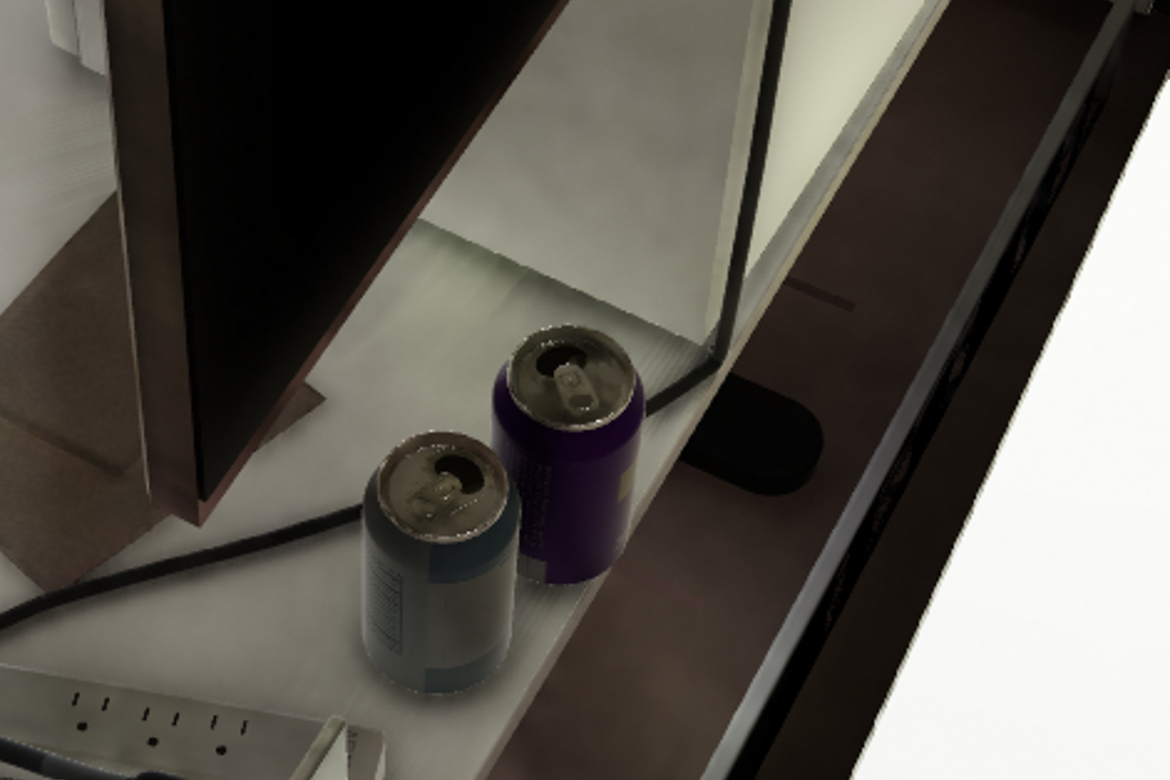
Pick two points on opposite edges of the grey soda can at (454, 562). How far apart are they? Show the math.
Physical size ~ 6.4 cm
Opposite edges: (363, 562), (516, 562)
Size in pixels = 516 - 363 = 153 px
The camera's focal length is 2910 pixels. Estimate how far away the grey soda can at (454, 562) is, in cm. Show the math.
Depth = focal length * physical size / size in pixels = 2910 * 6.4 / 153 = 121.7 cm
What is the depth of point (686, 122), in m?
1.269
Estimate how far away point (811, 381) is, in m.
2.312
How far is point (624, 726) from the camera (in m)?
2.115
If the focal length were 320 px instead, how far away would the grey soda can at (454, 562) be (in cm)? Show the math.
Depth = focal length * physical size / size in pixels = 320 * 6.4 / 153 = 13.4 cm
